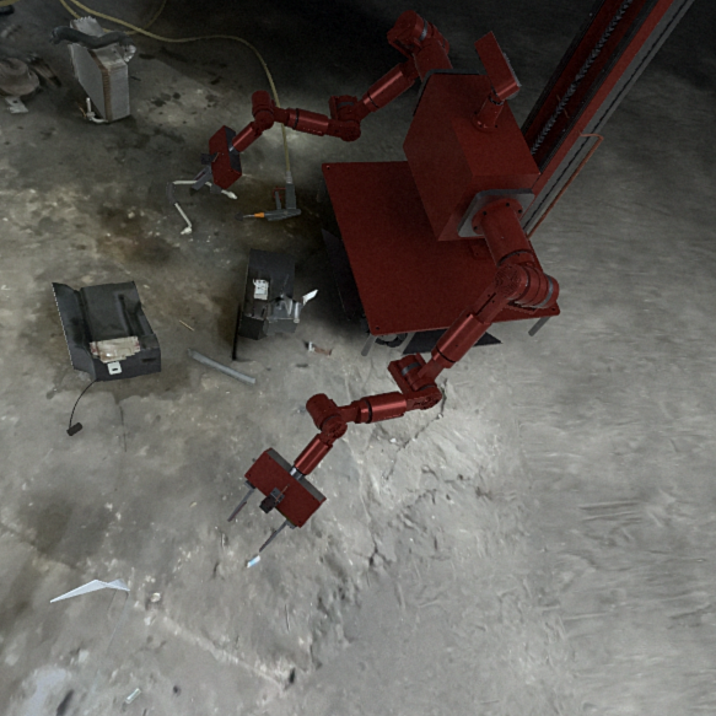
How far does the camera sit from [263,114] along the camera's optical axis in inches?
72.37

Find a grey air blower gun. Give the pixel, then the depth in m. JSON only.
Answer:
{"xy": [279, 213], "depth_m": 2.147}

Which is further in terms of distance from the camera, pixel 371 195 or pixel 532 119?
pixel 371 195

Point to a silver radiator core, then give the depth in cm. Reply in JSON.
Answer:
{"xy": [87, 66], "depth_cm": 209.0}

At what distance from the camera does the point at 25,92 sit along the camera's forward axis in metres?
2.12

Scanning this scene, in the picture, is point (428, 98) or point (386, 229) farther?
point (386, 229)

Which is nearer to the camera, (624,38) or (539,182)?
(624,38)

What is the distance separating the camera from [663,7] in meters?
1.30

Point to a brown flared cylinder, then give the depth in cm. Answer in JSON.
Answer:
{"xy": [10, 70], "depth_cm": 209.1}

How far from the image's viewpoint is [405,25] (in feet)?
5.69

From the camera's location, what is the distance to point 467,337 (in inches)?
58.25

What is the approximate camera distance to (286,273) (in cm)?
192.0

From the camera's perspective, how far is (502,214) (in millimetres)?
1506

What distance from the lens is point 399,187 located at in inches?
78.19

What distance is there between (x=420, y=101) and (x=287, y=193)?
0.66 meters

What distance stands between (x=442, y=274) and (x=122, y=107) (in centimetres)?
115.3

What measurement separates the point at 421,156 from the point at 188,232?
707 millimetres

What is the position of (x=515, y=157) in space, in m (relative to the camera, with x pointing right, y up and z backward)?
(0.346, 0.441, -1.528)

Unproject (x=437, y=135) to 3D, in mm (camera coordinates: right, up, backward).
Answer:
(184, 512, -1597)

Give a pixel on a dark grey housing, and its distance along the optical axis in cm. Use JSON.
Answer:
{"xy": [100, 316], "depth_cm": 173.0}

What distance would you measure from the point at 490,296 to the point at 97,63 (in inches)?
54.52

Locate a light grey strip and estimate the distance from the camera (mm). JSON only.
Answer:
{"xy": [213, 365], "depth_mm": 1854}
